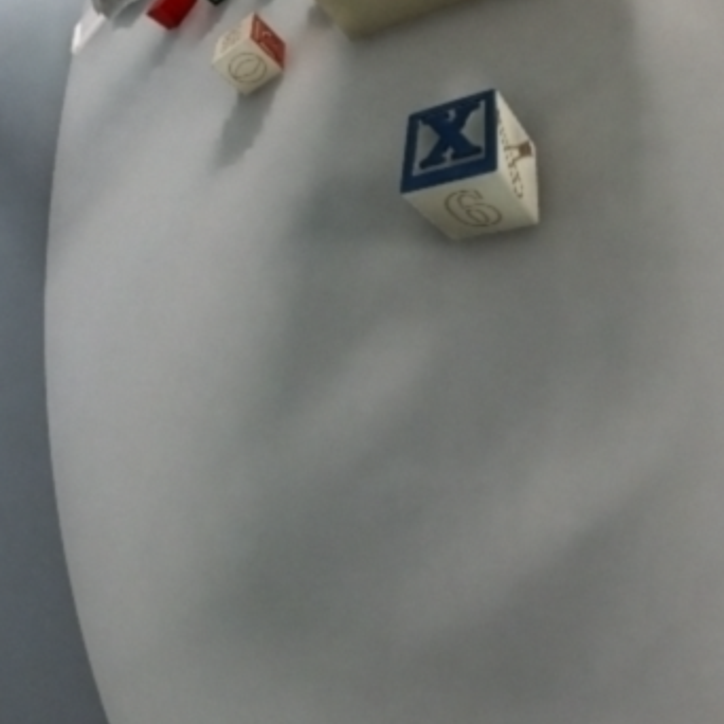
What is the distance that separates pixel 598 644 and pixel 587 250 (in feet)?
0.34

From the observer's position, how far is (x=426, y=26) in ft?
0.63

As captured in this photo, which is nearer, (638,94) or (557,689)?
(557,689)

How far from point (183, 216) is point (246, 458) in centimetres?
14.7

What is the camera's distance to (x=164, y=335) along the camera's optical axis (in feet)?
0.76

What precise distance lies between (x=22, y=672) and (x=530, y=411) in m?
0.24

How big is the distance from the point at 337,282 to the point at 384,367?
39mm

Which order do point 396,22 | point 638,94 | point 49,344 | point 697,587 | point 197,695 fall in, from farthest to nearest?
point 49,344 > point 396,22 > point 197,695 > point 638,94 > point 697,587

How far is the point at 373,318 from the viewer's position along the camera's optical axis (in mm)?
165

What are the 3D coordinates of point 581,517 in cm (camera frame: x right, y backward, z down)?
(5.2, -11.3, 4.0)

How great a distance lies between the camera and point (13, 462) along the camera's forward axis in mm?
242

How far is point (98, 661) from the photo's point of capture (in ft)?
0.64

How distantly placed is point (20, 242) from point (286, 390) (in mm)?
339

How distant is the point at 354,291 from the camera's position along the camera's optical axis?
0.17 meters

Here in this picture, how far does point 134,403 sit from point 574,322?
0.647 ft

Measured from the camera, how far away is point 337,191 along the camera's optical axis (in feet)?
0.63

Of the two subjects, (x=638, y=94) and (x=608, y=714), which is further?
(x=638, y=94)

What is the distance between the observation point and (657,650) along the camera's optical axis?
0.09 m

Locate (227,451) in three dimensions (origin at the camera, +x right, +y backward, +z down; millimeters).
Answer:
(-49, -185, 35)

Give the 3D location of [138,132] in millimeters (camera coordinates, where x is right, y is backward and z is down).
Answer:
(-181, -348, -175)

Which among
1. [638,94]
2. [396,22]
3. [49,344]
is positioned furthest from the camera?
[49,344]

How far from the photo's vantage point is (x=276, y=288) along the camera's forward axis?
0.642 ft

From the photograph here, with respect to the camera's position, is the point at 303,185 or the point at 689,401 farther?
the point at 303,185
